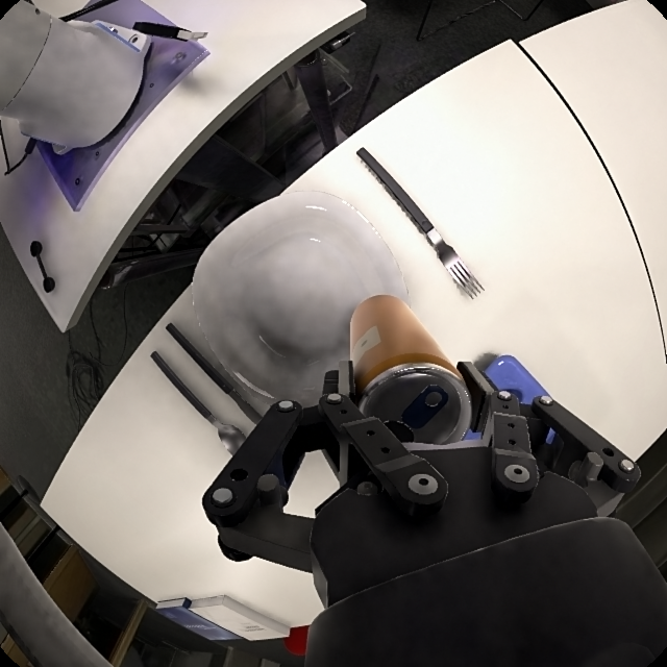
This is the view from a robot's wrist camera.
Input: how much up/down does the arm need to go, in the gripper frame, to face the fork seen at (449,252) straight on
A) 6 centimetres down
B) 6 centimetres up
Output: B) 6 centimetres up
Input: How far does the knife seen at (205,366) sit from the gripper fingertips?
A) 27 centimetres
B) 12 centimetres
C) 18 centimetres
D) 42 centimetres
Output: A) 27 centimetres
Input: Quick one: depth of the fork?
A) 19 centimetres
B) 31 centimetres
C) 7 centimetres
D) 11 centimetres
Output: B) 31 centimetres
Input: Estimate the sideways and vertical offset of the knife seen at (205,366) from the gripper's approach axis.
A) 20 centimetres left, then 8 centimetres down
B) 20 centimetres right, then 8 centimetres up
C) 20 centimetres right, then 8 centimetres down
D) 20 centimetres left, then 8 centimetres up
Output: A) 20 centimetres left, then 8 centimetres down
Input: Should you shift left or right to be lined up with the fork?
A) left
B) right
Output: B) right
